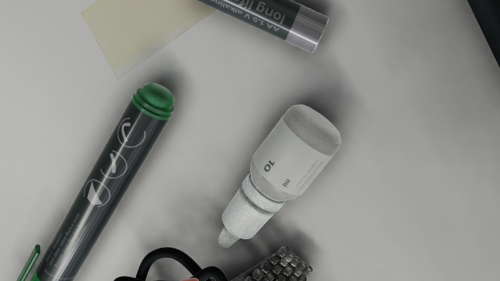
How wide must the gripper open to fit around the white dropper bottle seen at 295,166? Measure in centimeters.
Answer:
roughly 2.3 cm
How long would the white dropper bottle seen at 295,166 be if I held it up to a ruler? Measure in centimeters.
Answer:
Probably 3.6 cm.
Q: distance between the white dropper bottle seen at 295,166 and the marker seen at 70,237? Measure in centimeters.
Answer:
approx 9.6 cm
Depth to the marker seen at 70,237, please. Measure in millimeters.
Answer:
Its depth is about 202 mm.
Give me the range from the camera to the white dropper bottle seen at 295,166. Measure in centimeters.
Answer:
Close to 17.9 cm.
